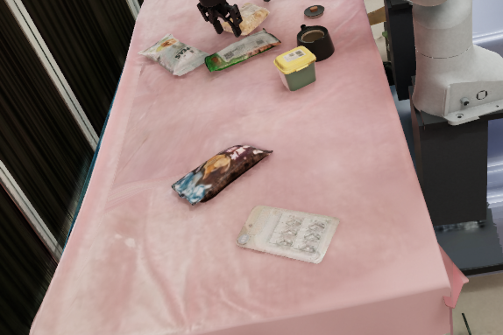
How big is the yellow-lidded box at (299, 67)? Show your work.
Actual size ≈ 9.6 cm
Edges: (280, 76), (316, 59)
Size in the image = √((316 - 280)² + (76 - 59)²) = 40 px
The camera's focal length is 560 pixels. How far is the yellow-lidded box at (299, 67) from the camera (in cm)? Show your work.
Depth = focal length × actual size / size in the image = 560 × 9.6 / 40 = 134.4 cm
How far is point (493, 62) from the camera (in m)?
1.128
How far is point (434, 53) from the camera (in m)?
1.085
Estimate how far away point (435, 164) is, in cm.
124.8
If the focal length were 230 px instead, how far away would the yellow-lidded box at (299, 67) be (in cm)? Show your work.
Depth = focal length × actual size / size in the image = 230 × 9.6 / 40 = 55.2 cm
